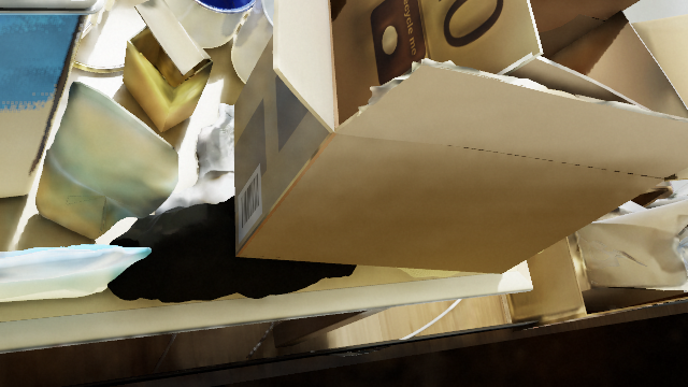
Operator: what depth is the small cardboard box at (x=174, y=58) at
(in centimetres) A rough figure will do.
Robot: 62 cm
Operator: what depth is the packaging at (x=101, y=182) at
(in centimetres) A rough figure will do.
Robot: 55 cm
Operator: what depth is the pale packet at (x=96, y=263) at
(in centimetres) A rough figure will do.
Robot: 44 cm
